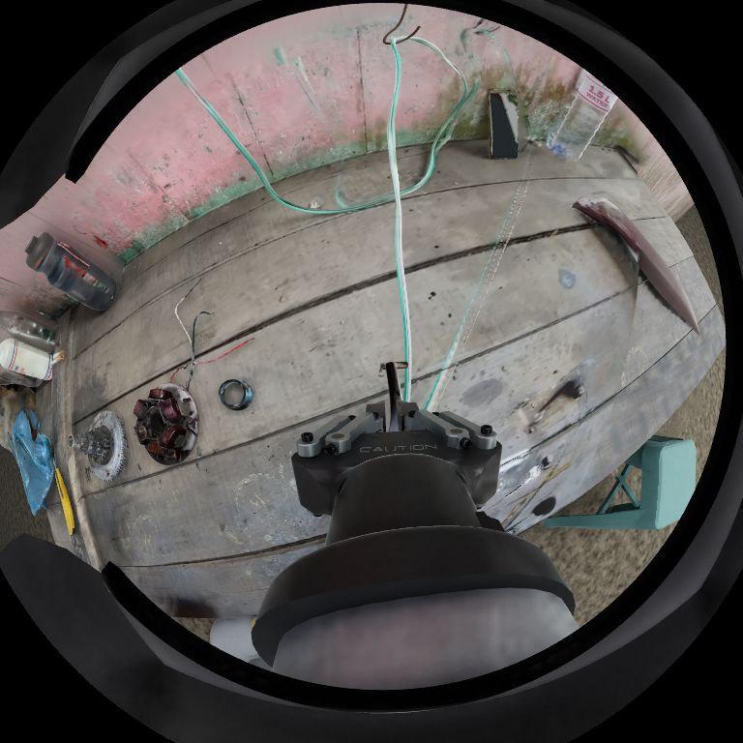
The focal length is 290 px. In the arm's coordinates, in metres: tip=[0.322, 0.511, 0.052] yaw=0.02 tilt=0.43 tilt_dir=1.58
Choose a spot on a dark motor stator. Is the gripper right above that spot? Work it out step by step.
Dark motor stator: pixel (165, 429)
Spot straight below the gripper: (387, 415)
Gap right in the picture ≈ -0.283 m
Gap up in the picture ≈ -0.023 m
Picture right, in the arm's axes = (cos(yaw), sin(yaw)) = (cos(0.02), sin(0.02)) = (1.000, 0.020)
Picture up, in the arm's axes = (-sin(yaw), cos(yaw)) = (-0.020, 1.000)
Move = gap right × picture right + gap up × picture up = -0.283 × (1.000, 0.020) + (-0.023) × (-0.020, 1.000) = (-0.283, -0.029) m
Goal = tip + move = (0.322, 0.511) + (-0.283, -0.029) = (0.039, 0.482) m
Distance to move = √((-0.283)² + (-0.029)²) = 0.284 m
Lined up (within 0.02 m)? 0.284 ≥ 0.02, so no
